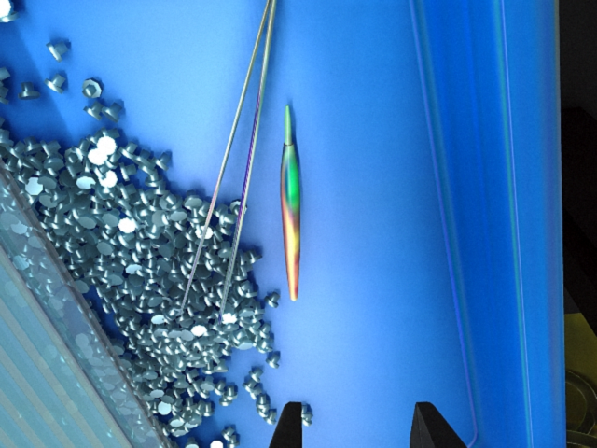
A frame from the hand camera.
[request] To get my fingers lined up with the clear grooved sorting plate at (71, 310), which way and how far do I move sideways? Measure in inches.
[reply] Probably 3.3 inches left.
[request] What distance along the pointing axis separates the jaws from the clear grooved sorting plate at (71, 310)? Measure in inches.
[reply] 2.2 inches in the pointing direction.
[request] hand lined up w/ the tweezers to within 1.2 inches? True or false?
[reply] false
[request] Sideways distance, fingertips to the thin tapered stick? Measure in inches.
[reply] It comes to 0.6 inches left.
